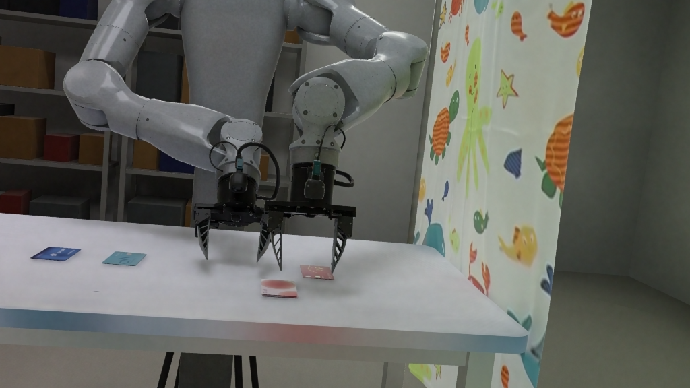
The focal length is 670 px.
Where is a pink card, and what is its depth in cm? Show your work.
Location: (291, 291)
Edges: (261, 286), (296, 288)
Apparent span = sqrt((296 - 261)**2 + (288 - 286)**2) = 35 px
Real span ~ 5.4 cm
Depth = focal length * real span / apparent span = 670 * 5.4 / 35 = 103.4 cm
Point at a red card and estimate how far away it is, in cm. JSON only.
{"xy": [326, 272], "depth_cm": 116.8}
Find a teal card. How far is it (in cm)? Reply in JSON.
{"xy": [137, 258], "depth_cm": 113.0}
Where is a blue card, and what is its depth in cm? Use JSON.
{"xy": [69, 252], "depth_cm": 111.8}
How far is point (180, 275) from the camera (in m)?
1.060
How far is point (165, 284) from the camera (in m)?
1.004
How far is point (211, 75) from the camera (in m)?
1.427
